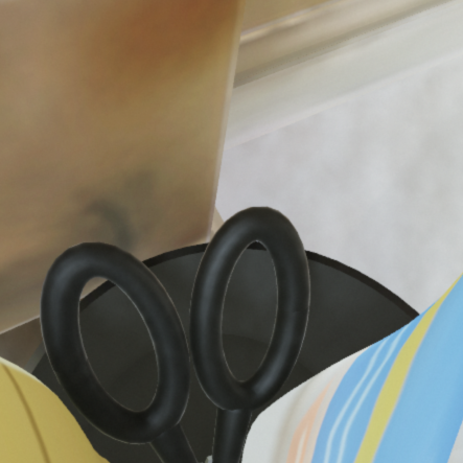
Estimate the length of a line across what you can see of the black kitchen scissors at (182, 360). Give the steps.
True span ≈ 6.6 cm
Edge pixels: (61, 386), (305, 334)
Apparent span = √((305 - 61)² + (386 - 334)²) = 249 px
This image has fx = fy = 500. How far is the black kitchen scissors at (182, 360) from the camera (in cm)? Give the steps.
Depth = focal length · true span / apparent span = 500 · 6.6 / 249 = 13.3 cm
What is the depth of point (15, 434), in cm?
9.0
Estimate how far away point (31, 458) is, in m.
0.09
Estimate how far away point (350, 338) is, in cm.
16.8
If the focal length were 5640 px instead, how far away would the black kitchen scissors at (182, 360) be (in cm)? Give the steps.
Depth = focal length · true span / apparent span = 5640 · 6.6 / 249 = 149.5 cm
